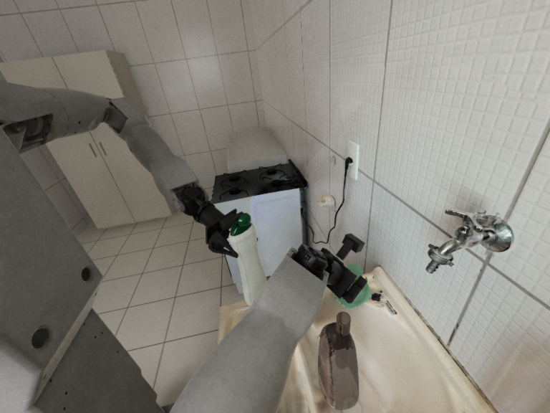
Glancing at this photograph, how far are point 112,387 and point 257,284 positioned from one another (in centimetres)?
38.3

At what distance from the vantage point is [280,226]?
1.573m

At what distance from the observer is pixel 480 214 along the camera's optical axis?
331 mm

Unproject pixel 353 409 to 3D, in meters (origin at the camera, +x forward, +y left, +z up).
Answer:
(0.618, -0.207, -0.534)

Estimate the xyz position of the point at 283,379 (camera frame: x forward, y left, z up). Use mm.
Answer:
(282, -11, -208)

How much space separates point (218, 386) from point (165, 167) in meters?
0.577

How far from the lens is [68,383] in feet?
1.361

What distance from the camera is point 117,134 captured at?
76.5cm

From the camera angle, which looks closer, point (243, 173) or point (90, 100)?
point (90, 100)

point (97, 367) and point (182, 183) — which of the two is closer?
point (97, 367)

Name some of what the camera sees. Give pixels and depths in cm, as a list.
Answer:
- chrome tap handle (471,219): 32.5 cm
- white bottle (252,279): 62.8 cm
- white wall outlet (351,170): 79.8 cm

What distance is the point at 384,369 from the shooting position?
0.665 m

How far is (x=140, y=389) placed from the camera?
613 mm

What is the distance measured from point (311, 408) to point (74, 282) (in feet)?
1.951

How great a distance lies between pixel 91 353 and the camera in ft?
1.563

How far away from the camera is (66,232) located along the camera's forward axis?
398mm

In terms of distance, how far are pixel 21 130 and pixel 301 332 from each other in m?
0.619
